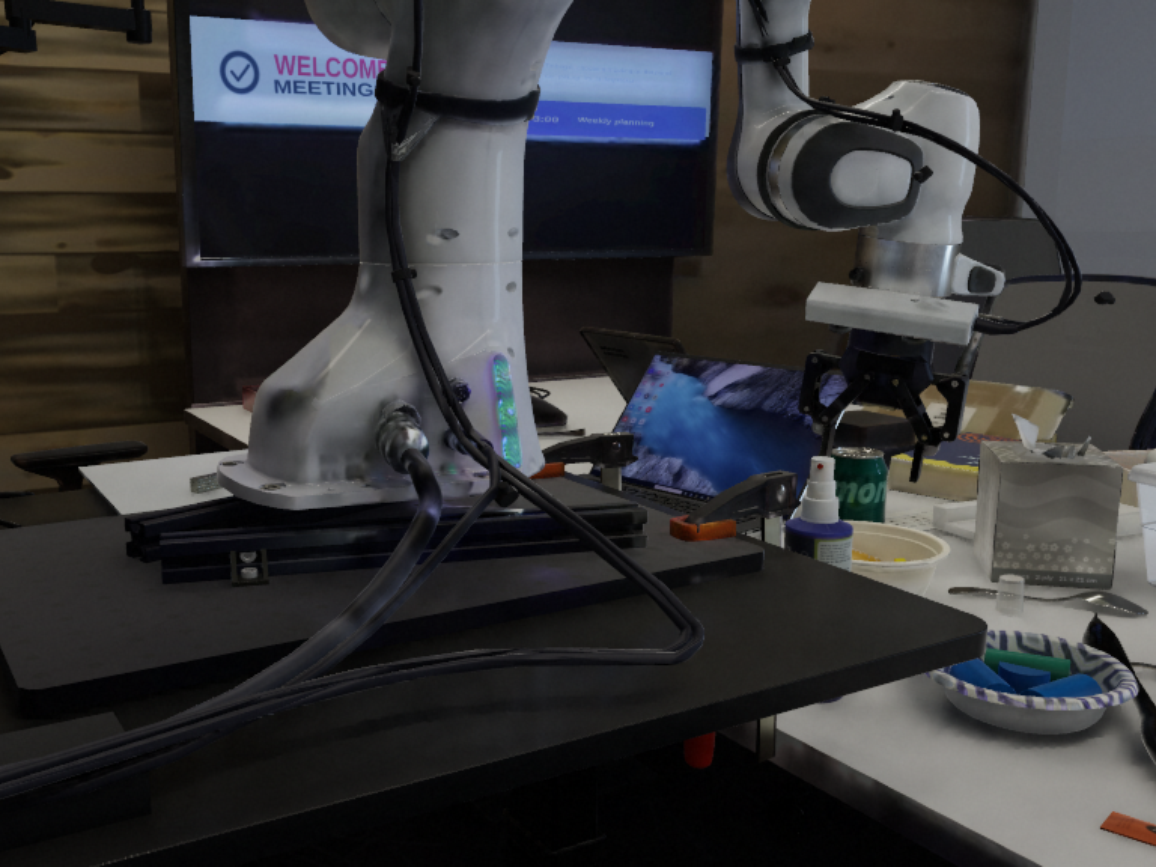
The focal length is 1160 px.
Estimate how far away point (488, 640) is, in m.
0.63
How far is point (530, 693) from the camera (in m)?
0.56
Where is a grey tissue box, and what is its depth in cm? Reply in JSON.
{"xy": [1073, 521], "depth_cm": 115.9}
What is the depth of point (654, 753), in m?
2.47
